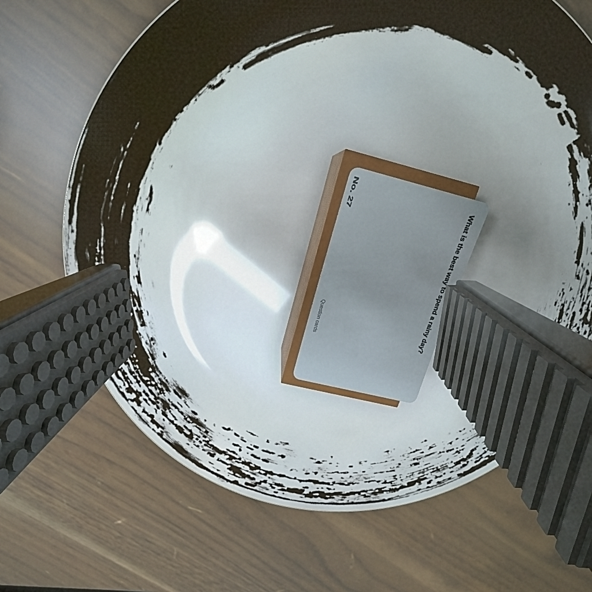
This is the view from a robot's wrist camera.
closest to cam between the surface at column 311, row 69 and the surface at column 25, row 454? the surface at column 25, row 454
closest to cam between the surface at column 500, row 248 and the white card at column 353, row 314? the white card at column 353, row 314
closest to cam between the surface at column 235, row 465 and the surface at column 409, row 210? the surface at column 409, row 210
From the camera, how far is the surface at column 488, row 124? 17.4 cm
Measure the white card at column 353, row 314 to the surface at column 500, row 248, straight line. 9.0 cm
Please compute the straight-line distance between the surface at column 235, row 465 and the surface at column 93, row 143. 16.8 cm
